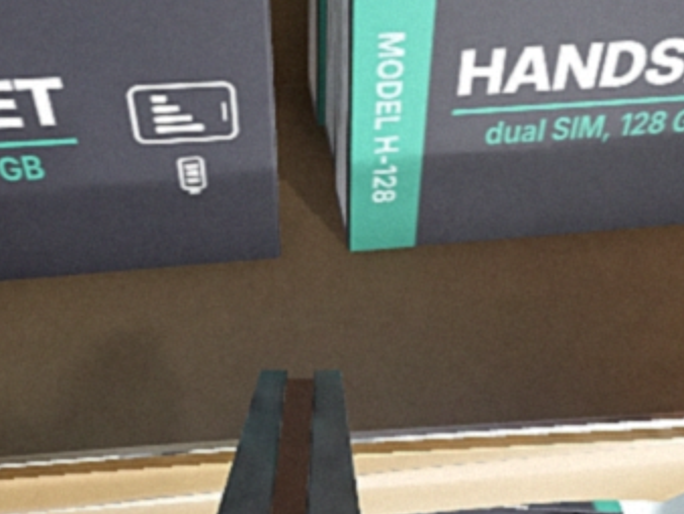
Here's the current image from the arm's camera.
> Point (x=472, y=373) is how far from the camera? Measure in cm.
Point (x=472, y=373) sits about 25.5 centimeters away.
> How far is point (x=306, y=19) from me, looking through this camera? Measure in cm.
Its depth is about 37.4 centimeters.
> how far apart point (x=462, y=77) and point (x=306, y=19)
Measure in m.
About 0.134 meters, straight-line.
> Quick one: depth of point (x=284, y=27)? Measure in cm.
Around 37.5 centimeters.
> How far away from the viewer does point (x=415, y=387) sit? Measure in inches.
It's roughly 9.9 inches from the lens.
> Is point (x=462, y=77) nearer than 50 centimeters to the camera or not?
yes
